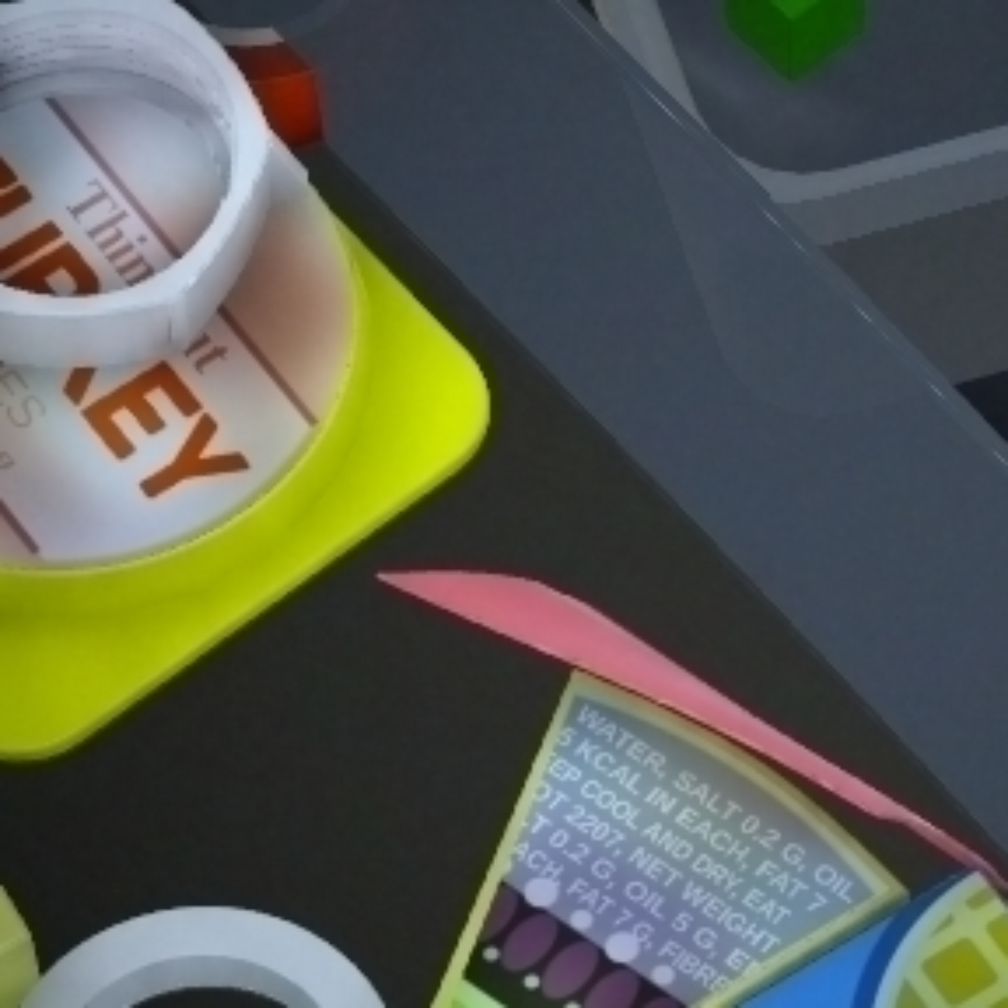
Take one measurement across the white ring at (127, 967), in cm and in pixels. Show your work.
True size ≈ 1.1 cm
Opposite edges: (201, 907), (201, 986)
Size in the image = 986 − 907 = 79 px
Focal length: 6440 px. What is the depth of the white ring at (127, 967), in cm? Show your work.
Depth = focal length × true size ÷ size in the image = 6440 × 1.1 ÷ 79 = 89.7 cm
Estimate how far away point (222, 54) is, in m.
0.932
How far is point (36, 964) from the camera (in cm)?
87.5
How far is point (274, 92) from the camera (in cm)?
94.7
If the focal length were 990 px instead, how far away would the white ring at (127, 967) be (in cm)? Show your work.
Depth = focal length × true size ÷ size in the image = 990 × 1.1 ÷ 79 = 13.8 cm
